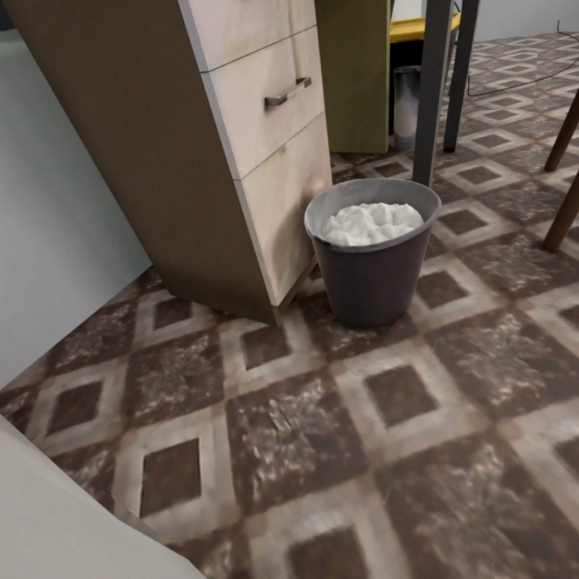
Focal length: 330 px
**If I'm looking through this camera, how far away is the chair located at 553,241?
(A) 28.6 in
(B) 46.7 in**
A

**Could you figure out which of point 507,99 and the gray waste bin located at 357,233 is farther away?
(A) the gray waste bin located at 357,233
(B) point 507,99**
B

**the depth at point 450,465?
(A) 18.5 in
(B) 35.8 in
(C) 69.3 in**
A

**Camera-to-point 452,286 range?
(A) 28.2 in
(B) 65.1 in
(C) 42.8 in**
A

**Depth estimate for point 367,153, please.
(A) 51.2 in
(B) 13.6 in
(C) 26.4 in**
A

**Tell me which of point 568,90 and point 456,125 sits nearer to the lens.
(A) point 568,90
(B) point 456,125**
B

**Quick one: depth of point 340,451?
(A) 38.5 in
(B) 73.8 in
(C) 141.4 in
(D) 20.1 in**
D

